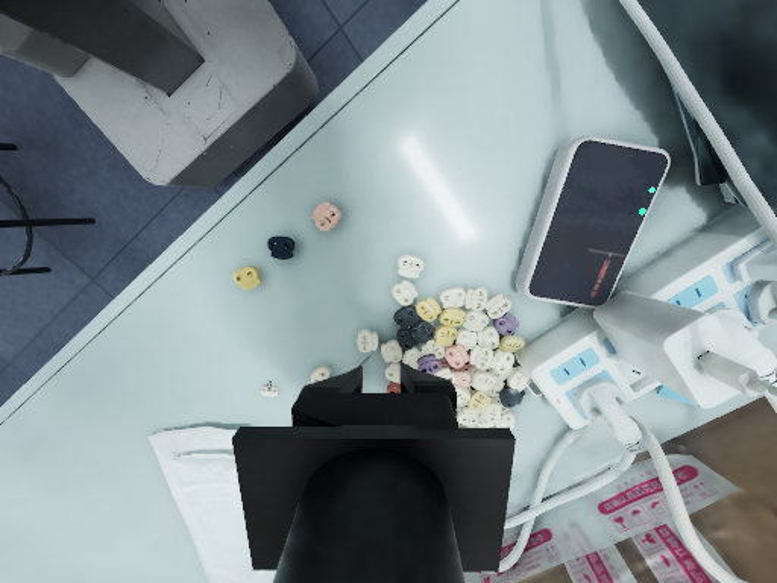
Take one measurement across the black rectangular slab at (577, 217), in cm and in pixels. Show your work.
Actual size ≈ 6.6 cm
Opposite edges: (540, 205), (637, 237)
Size in pixels = √((637 − 540)² + (237 − 205)²) = 102 px
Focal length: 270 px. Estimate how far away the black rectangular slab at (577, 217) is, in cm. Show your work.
Distance from the camera = focal length × actual size ÷ size in pixels = 270 × 6.6 ÷ 102 = 17.5 cm
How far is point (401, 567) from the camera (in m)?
0.063
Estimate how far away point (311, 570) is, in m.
0.064
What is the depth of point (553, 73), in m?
0.163
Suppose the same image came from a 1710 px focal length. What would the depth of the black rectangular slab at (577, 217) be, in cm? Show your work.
Distance from the camera = focal length × actual size ÷ size in pixels = 1710 × 6.6 ÷ 102 = 110.6 cm
